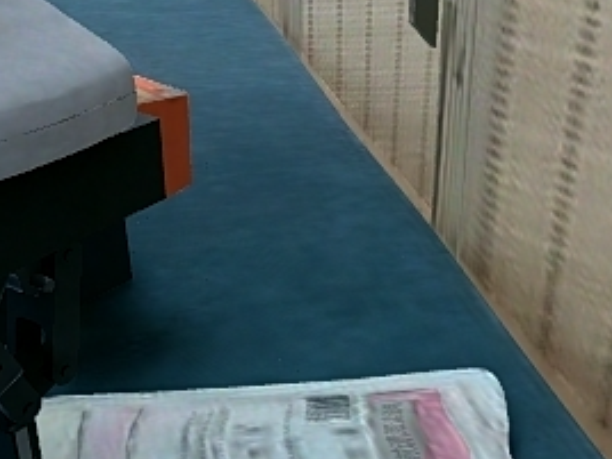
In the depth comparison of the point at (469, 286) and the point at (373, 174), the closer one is the point at (469, 286).
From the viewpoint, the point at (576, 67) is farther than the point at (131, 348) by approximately 98 mm.
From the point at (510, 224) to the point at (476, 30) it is 152 mm.
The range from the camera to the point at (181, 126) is 463 mm.
